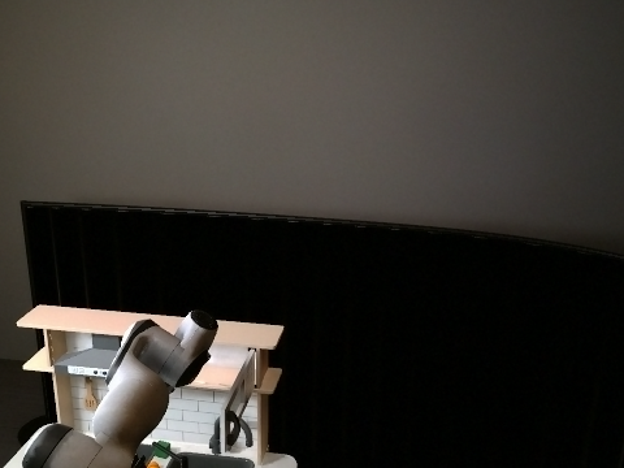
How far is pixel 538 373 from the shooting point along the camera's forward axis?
260.5 cm

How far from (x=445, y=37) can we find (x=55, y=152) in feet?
5.961

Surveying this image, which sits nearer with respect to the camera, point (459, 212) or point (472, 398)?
point (472, 398)

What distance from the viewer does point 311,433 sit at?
2.950 metres

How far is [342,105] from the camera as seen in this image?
2965mm

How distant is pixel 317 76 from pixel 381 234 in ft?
2.569

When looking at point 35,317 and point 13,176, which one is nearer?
point 35,317

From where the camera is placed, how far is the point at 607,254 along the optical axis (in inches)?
91.33

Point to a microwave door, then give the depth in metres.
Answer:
(230, 430), 1.699 metres

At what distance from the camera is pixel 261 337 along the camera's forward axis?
1.891m

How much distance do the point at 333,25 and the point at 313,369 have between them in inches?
55.43

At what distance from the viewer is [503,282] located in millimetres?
2550

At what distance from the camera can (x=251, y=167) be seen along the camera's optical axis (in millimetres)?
3119

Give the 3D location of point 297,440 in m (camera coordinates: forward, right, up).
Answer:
(2.932, -0.062, -0.862)

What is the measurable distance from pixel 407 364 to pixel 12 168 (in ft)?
6.645

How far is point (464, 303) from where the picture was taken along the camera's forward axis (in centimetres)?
258.8

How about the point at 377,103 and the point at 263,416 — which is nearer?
the point at 263,416

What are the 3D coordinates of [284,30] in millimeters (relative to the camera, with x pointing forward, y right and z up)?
(2905, -115, 842)
